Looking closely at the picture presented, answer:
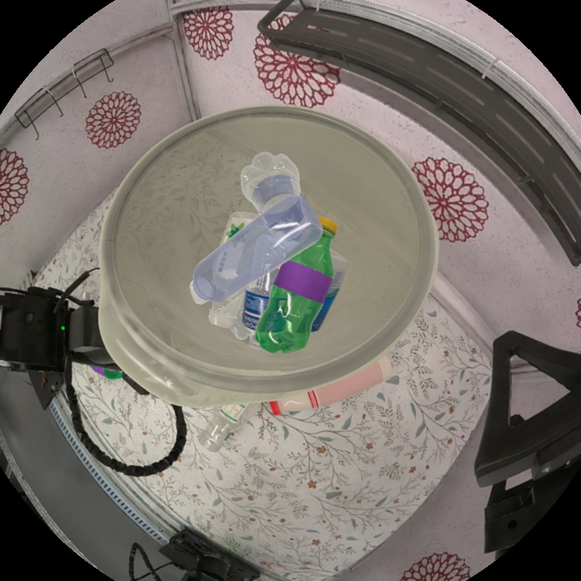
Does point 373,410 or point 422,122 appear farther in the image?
point 373,410

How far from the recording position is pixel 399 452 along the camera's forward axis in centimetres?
34.4

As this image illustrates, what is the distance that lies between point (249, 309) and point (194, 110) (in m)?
0.69

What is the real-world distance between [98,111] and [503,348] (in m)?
0.81

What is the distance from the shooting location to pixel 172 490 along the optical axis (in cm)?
29.2

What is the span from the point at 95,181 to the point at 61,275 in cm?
29.3

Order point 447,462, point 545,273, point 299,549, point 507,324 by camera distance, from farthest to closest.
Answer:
1. point 507,324
2. point 447,462
3. point 299,549
4. point 545,273

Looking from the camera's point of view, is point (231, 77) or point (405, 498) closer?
point (405, 498)

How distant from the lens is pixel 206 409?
0.35 metres

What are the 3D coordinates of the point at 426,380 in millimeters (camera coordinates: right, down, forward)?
(272, 181, 390)

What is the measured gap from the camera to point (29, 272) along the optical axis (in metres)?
0.40

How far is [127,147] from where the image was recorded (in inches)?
19.16

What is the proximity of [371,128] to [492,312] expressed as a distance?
45.9 centimetres

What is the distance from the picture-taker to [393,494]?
31.1 centimetres

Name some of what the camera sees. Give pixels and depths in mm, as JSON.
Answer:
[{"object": "green plastic bottle", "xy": [308, 280], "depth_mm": 235}, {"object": "gray wall shelf", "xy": [504, 136], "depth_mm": 105}]

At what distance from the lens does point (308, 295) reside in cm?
23.6

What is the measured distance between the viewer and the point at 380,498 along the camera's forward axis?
309 millimetres

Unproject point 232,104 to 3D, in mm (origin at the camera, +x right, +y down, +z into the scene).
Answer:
(-152, -489, 466)
